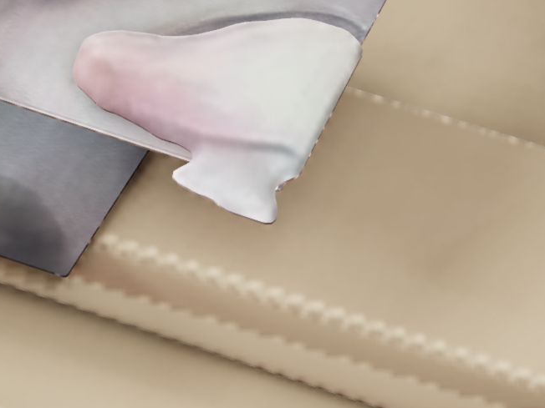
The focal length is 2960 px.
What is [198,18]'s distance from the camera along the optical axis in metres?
0.73

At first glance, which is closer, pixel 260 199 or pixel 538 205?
pixel 260 199

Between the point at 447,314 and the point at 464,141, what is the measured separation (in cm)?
6.2

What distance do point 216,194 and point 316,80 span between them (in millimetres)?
40

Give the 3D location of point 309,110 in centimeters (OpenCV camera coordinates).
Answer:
(0.9, -2.2, 71.0)

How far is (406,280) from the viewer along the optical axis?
73.3cm

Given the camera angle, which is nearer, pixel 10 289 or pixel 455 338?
pixel 455 338

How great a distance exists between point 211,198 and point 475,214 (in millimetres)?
83

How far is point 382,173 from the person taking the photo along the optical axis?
2.492 feet

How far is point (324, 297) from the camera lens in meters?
0.73

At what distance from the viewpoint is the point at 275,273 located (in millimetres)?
734

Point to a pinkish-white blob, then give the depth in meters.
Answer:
(283, 75), 0.715 meters

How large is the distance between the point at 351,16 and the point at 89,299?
0.10 m

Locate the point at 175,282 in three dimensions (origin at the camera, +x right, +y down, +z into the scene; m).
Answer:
(-0.024, 0.020, 0.739)

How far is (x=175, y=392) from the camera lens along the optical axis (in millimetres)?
745

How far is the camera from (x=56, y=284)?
2.490 ft

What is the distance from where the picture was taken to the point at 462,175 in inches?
29.90

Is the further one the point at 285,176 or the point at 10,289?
the point at 10,289
